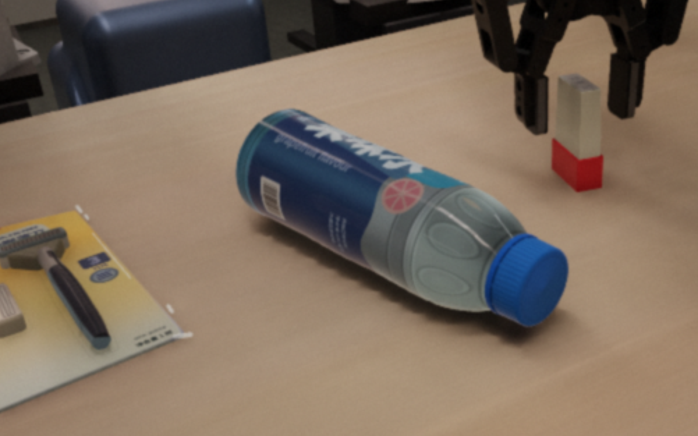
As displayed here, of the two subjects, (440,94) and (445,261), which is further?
(440,94)

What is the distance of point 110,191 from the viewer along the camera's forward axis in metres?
0.605

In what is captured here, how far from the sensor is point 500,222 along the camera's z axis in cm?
41.2

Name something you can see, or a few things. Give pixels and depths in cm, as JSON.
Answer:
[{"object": "yellow blister pack", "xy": [38, 280], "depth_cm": 50.2}]

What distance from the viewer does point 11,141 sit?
0.706 meters

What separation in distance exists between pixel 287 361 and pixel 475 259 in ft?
0.331

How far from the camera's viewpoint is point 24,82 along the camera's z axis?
2.609 ft

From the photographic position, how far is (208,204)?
574 mm

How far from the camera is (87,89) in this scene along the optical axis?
39.82 inches

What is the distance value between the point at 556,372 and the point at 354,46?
525 millimetres

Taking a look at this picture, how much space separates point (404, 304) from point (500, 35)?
16.3 cm

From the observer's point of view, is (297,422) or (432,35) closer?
(297,422)

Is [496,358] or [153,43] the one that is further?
[153,43]

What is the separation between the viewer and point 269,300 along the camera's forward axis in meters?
0.466

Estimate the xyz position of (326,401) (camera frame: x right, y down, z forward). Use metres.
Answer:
(-0.010, 0.081, 0.389)

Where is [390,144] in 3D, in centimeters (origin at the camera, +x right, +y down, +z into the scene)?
(3.0, -5.3, 63.4)

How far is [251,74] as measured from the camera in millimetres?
803

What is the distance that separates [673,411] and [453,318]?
11.5 centimetres
